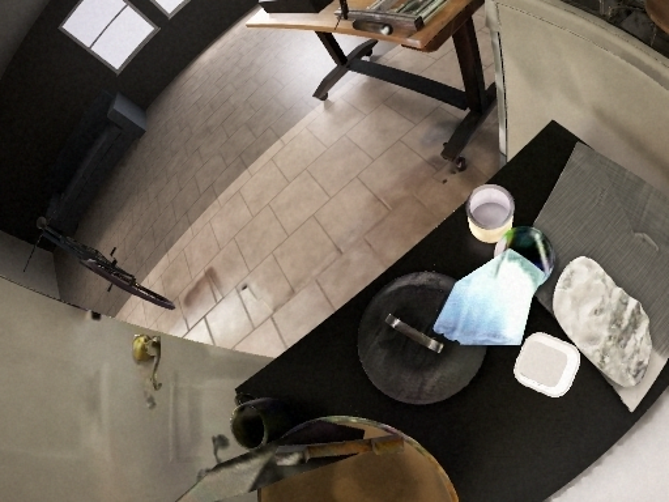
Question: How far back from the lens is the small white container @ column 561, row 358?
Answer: 376 mm

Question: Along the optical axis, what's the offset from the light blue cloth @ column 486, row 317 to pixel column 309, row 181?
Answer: 1323 mm

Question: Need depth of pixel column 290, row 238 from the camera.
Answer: 1674 mm

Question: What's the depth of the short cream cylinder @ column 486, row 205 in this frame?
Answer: 514 mm

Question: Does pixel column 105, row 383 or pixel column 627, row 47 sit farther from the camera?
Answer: Pixel column 105, row 383

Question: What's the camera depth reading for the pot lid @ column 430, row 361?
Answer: 450 mm

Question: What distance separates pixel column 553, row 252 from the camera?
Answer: 418 mm

